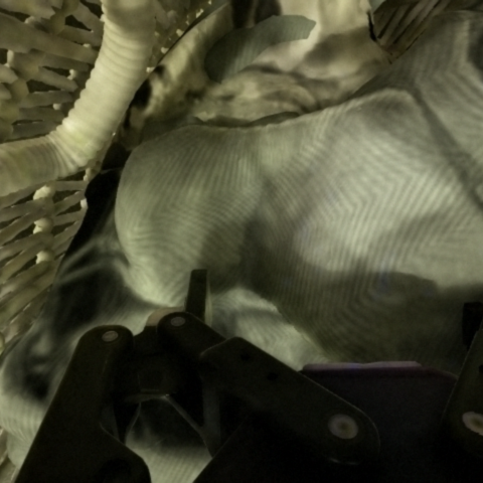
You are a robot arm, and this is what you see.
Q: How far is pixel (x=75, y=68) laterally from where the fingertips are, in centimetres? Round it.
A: 12 centimetres to the left
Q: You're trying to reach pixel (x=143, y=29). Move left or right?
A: left
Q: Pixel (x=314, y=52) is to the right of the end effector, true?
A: yes
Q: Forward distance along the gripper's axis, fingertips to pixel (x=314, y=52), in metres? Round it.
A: about 0.13 metres
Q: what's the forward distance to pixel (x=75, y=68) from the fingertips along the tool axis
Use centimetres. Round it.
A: about 8 centimetres
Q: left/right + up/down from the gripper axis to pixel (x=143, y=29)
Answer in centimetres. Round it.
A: 7 centimetres to the left; 10 centimetres up
